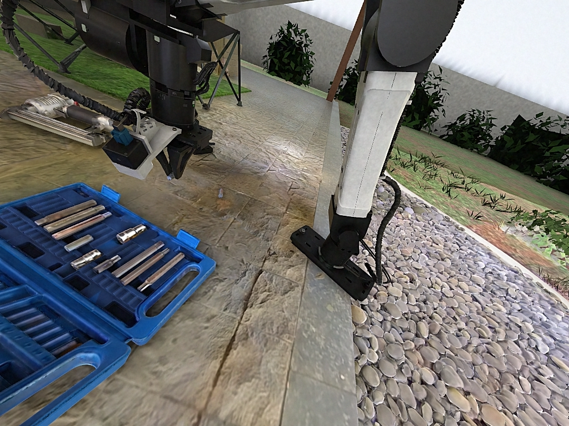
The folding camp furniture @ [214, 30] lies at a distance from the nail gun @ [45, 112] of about 86.6 cm.
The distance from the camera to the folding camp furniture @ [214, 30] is 97.6 cm.
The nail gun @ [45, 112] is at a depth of 50.4 cm.
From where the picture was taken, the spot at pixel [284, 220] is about 50.8 cm away.
